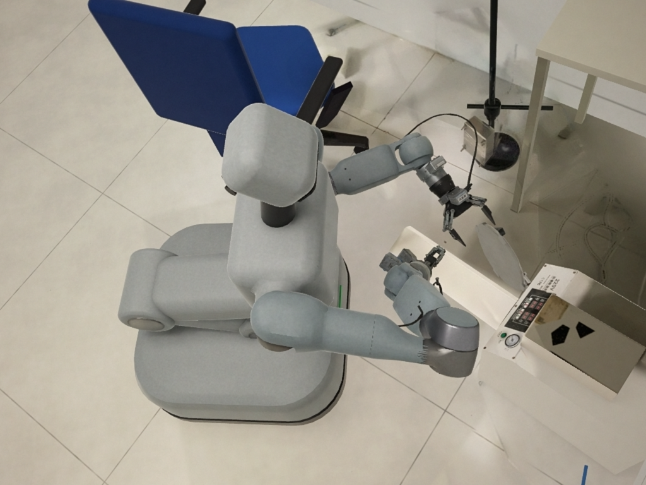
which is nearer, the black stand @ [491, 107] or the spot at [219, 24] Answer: The spot at [219, 24]
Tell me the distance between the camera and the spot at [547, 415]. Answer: 1.70 m
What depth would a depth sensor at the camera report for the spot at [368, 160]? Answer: 1.76 m
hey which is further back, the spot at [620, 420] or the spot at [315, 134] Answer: The spot at [620, 420]
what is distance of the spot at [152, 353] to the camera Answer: 1.80 m
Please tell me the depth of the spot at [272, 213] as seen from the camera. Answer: 1.24 m
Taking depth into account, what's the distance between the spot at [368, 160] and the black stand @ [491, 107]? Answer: 0.50 m
